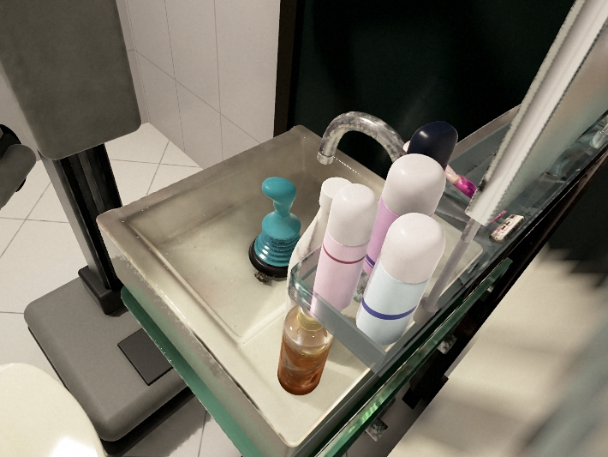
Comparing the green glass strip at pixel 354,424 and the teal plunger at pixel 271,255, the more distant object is the teal plunger.
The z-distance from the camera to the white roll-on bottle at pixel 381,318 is 22.9 cm.
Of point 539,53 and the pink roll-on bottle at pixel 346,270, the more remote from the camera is point 539,53.
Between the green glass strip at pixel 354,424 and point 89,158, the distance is 72.3 cm.
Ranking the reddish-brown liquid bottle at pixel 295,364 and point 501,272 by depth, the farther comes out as point 501,272.
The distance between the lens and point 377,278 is 21.7 cm.
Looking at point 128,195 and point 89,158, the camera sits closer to point 89,158.
